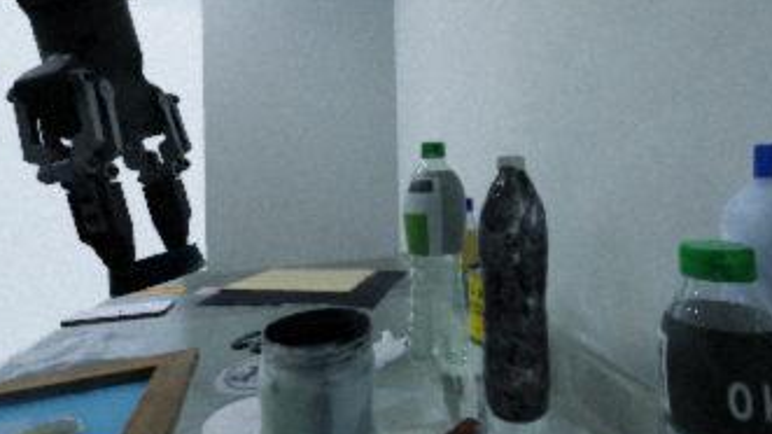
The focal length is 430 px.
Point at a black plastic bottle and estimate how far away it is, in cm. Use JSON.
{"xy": [504, 351], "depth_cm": 42.6}
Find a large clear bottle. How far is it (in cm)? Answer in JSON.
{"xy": [434, 327], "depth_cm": 53.2}
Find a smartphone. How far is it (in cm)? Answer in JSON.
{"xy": [113, 311], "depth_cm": 79.9}
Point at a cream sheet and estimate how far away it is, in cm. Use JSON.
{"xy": [313, 283], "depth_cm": 94.1}
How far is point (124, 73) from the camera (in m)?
0.265
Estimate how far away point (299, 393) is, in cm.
30.6
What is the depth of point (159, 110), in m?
0.285
